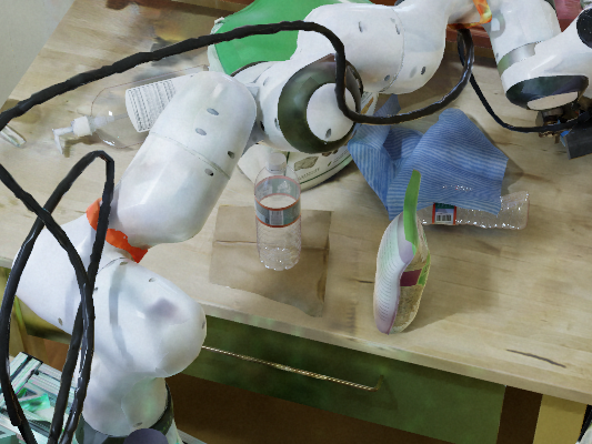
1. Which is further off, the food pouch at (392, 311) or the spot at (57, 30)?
spot at (57, 30)
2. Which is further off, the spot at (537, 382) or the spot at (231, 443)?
spot at (231, 443)
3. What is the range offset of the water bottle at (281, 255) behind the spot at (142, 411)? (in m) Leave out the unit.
0.28
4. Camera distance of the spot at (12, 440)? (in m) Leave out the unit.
1.88
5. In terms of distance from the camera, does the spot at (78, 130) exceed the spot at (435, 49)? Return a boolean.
true
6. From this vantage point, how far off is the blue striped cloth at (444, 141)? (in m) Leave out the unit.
2.07
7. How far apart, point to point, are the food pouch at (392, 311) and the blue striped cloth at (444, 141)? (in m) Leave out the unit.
0.34
